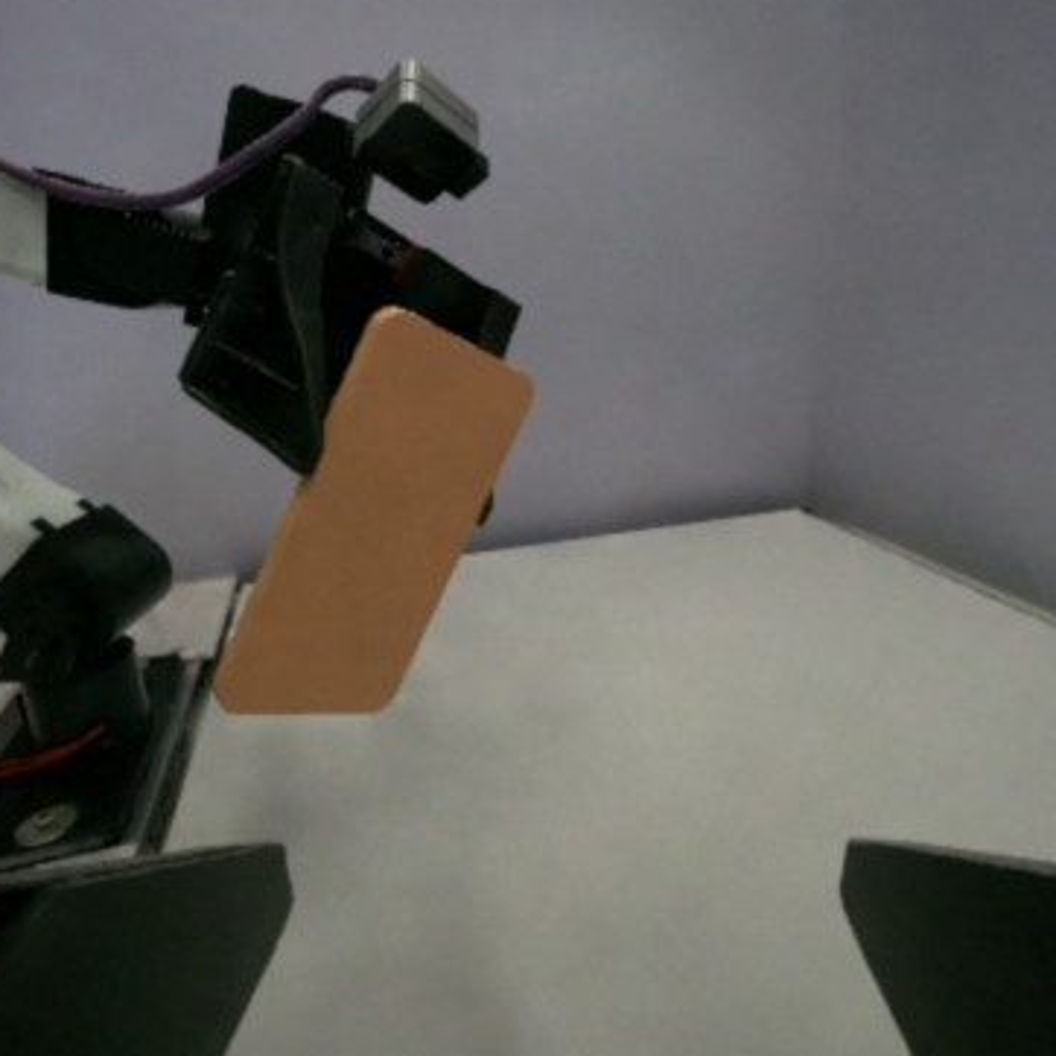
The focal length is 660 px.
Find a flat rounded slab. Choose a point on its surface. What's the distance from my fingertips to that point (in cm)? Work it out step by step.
Where the fingertips would meet: pixel (565, 824), depth ≈ 10.4 cm
Flat rounded slab: pixel (395, 541), depth ≈ 26.0 cm
Forward = object depth − fingertip depth = 26.0 − 10.4 = 15.6 cm
Right of the fingertips ≈ -6.7 cm
Down from the fingertips ≈ -3.3 cm
Straight-line distance = √(forward² + right² + down²) = √(15.6² + (-6.7)² + (-3.3)²) = 17.3 cm
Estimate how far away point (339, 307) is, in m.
0.306
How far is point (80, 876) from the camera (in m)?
0.065
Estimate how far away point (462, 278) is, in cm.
32.3
